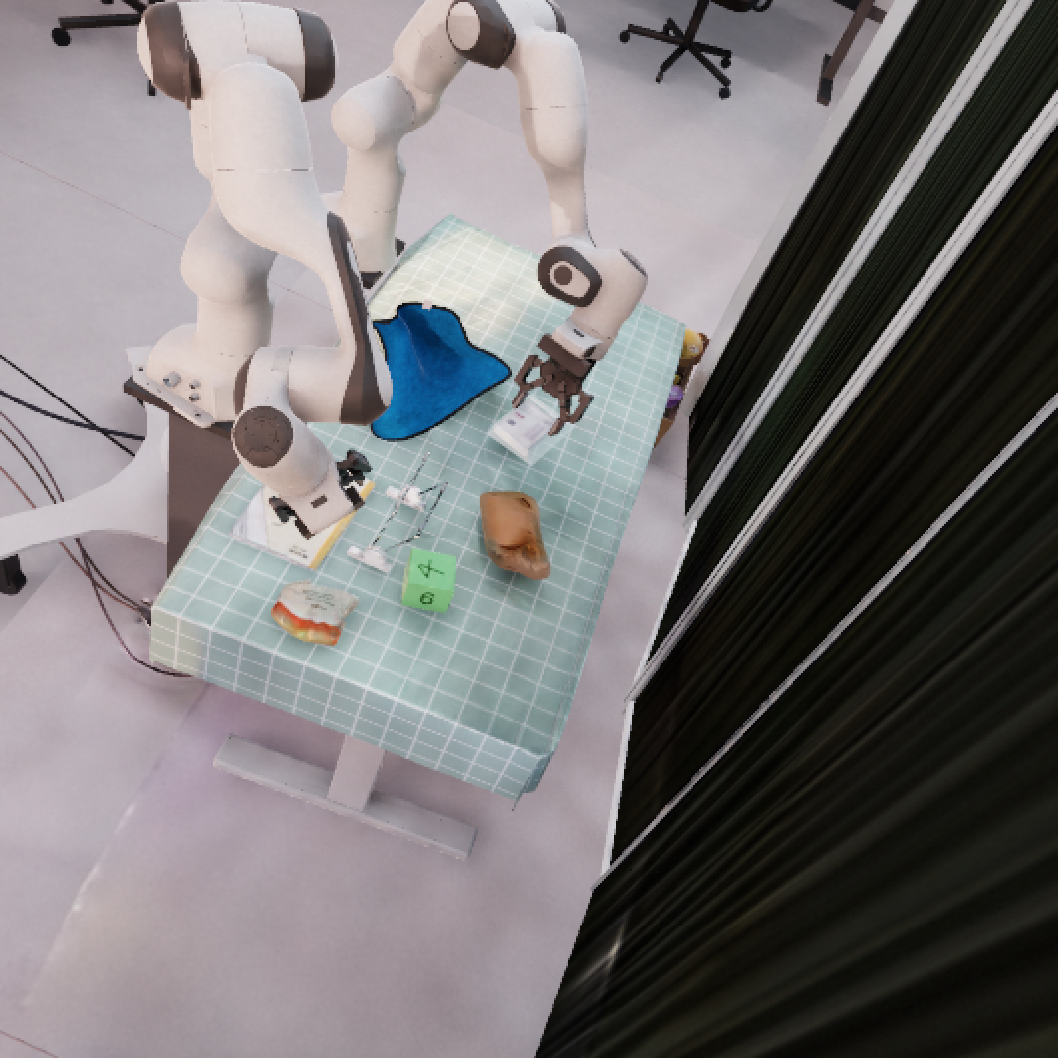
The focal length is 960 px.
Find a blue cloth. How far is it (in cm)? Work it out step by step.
Location: (431, 375)
Edges: (386, 319), (452, 416)
Span in pixels = √((452 − 386)² + (416 − 319)²) = 117 px
Physical span ≈ 21.8 cm
Distance = focal length × physical span / span in pixels = 960 × 21.8 / 117 = 178.9 cm
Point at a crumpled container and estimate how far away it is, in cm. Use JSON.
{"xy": [317, 606], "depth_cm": 142.4}
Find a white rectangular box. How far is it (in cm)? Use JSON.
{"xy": [532, 439], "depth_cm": 170.1}
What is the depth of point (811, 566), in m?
1.53
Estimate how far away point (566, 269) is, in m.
1.58
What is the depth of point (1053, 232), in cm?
115.7
